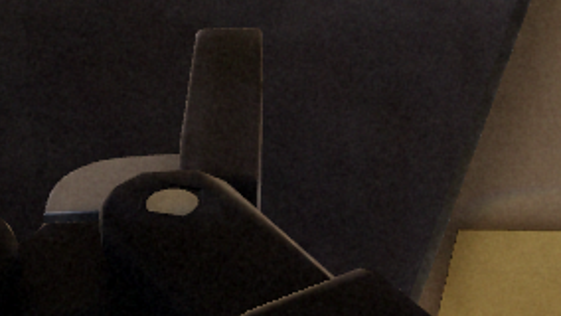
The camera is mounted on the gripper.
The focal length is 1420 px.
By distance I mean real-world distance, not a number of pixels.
How far is it from point [526, 107] over to point [319, 174]?
4.8 centimetres

Out of point [500, 249] and point [524, 6], which one is the farther away?
point [500, 249]

Please estimate how far point [500, 249] lies from point [504, 253].
0.2 centimetres

For this image, determine the depth of point [526, 107].
30.1 centimetres

